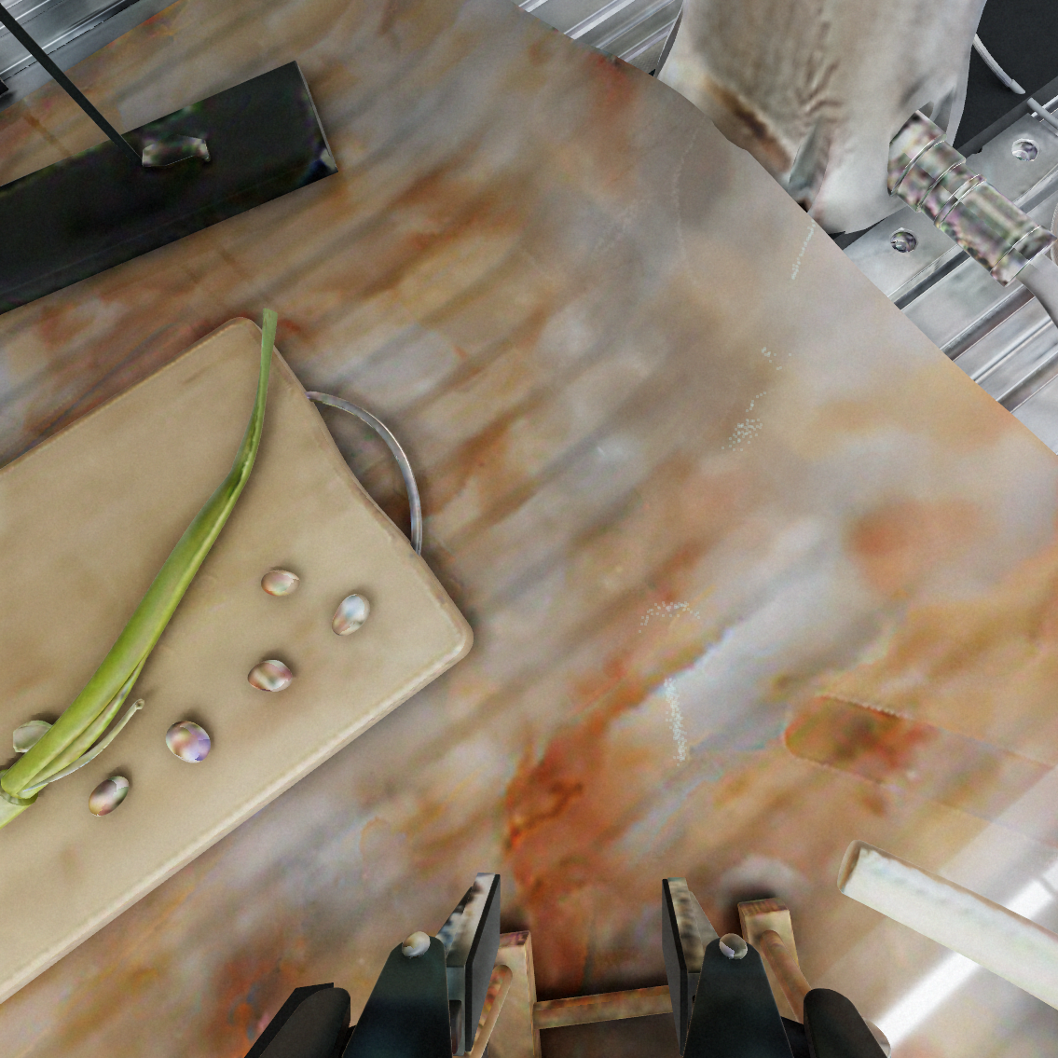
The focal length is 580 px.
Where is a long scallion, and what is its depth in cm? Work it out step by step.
Location: (949, 903)
Endpoints: (1013, 984), (1046, 928)
Apparent size = sqrt((1046 - 1013)^2 + (984 - 928)^2) = 65 px
True size ≈ 1.8 cm
Distance = focal length * true size / apparent size = 580 * 1.8 / 65 = 16.1 cm
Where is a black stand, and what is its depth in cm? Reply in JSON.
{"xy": [253, 124], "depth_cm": 35.8}
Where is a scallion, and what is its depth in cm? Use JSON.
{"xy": [22, 786], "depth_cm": 25.8}
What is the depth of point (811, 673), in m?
0.278
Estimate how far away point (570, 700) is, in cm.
28.2
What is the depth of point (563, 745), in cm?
27.7
